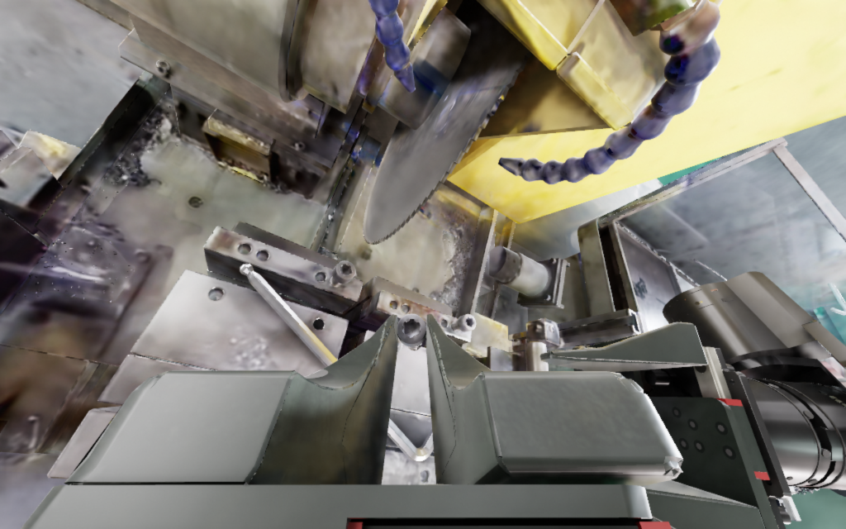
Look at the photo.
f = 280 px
| fingertip plane to the blue coolant hose seen at <681, 73> | 44 millimeters |
| fingertip plane to the circular saw blade seen at <470, 108> | 143 millimeters |
| hand lateral shift for the blue coolant hose seen at <681, 73> | 106 millimeters to the right |
